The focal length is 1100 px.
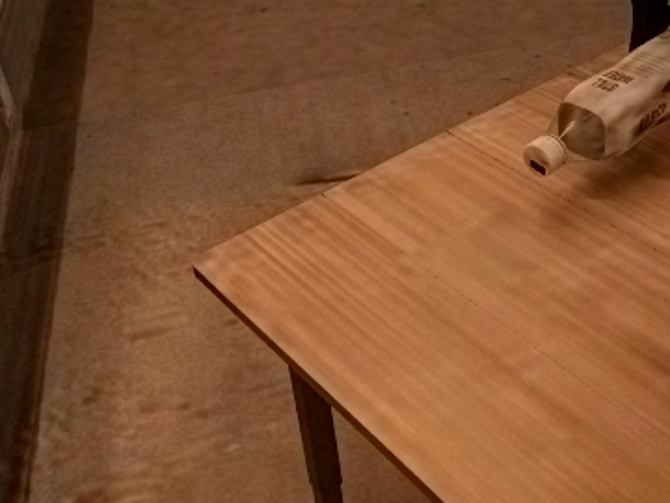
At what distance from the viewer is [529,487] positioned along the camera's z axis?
2.494ft

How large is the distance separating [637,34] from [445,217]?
230 millimetres

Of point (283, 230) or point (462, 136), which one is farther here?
point (462, 136)

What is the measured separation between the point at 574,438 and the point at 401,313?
181mm

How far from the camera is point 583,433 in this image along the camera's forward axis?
0.79m

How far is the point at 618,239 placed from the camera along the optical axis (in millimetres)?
956

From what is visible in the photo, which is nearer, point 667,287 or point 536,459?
point 536,459

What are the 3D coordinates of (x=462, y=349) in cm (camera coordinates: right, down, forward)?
(9.7, 7.6, 87.0)

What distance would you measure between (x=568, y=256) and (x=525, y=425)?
0.636ft

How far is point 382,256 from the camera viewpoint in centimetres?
97.0

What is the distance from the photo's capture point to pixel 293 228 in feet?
3.33

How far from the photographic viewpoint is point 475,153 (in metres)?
1.08

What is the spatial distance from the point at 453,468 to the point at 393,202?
0.32 m

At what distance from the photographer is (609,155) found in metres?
0.96

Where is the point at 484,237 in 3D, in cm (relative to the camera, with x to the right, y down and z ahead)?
(12.7, -1.2, 97.6)

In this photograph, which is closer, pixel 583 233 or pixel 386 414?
pixel 386 414

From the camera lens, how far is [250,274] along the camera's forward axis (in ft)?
3.18
